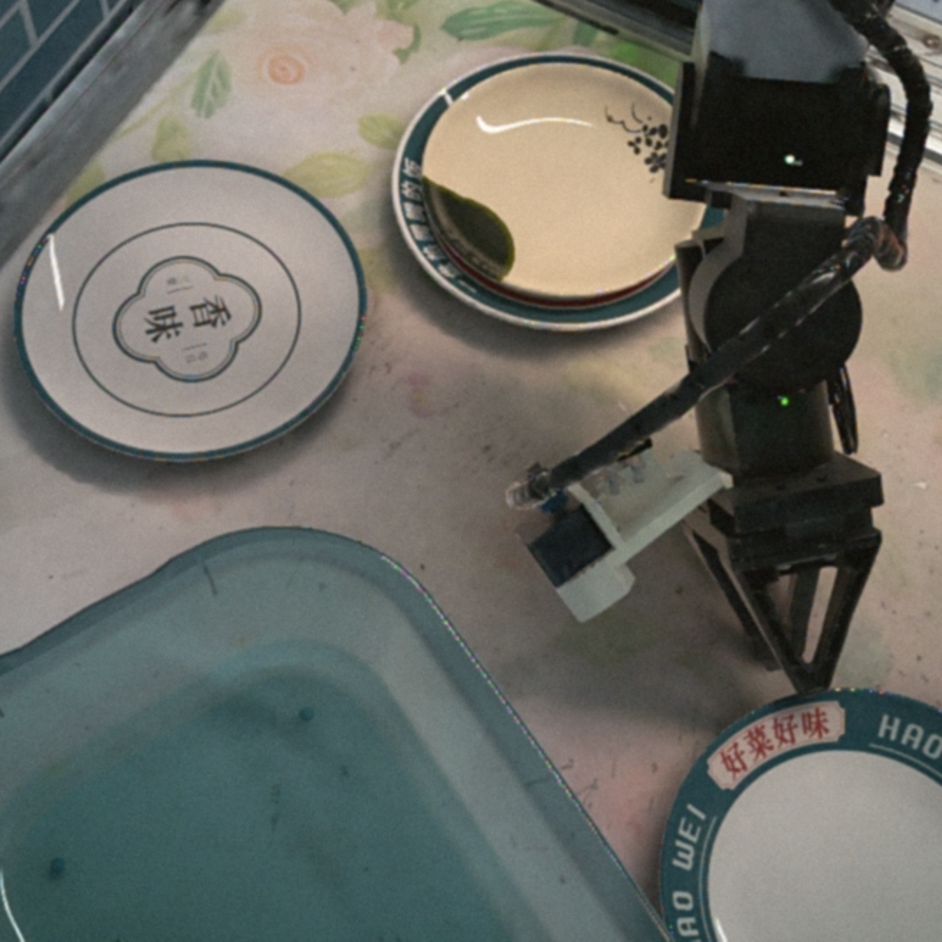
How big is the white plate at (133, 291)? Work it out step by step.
Actual size ≈ 18.0 cm
Edge pixels: (14, 310), (366, 310)
Size in the image = 366 - 14 = 352 px
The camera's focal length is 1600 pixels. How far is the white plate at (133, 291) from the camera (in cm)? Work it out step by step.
Depth = focal length * actual size / size in the image = 1600 * 18.0 / 352 = 81.8 cm
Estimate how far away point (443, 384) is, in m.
0.822
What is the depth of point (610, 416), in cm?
81.3
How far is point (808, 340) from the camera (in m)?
0.606
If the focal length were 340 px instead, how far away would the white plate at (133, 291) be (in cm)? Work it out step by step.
Depth = focal length * actual size / size in the image = 340 * 18.0 / 352 = 17.4 cm
